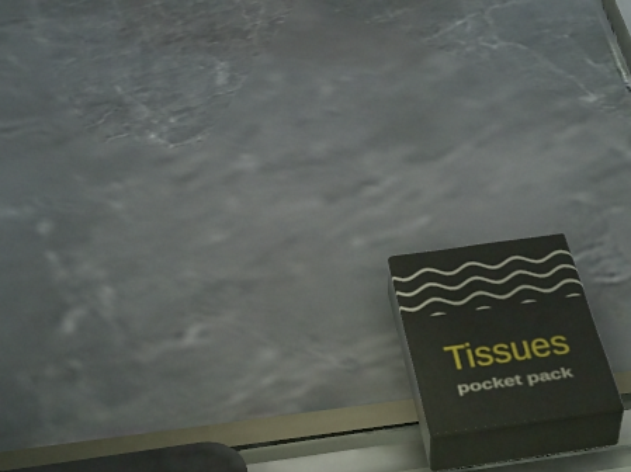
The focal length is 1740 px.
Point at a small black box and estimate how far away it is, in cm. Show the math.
Pixel: (503, 398)
Edge pixels: (404, 365), (599, 336)
Span in pixels = √((599 - 404)² + (365 - 336)²) = 197 px
Actual span ≈ 4.8 cm
Distance = focal length × actual span / span in pixels = 1740 × 4.8 / 197 = 42.4 cm
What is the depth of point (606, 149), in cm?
49.5
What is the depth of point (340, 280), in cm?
46.4
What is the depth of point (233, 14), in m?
0.536
